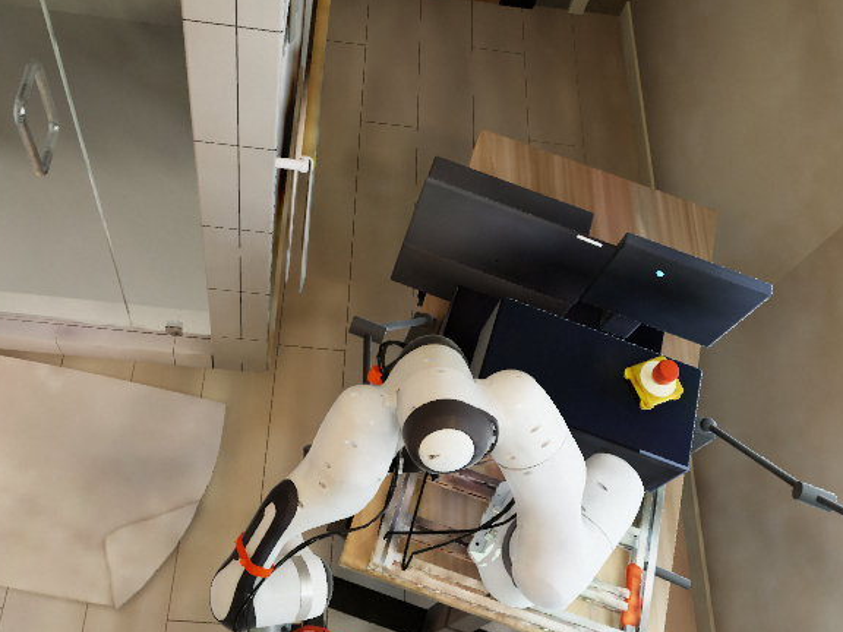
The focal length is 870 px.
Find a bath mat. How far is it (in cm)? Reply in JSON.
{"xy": [104, 493], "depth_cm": 227.5}
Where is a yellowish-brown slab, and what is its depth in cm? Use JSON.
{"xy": [319, 34], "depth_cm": 167.9}
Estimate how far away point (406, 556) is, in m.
1.53
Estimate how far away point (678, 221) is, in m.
2.07
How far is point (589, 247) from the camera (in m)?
1.55
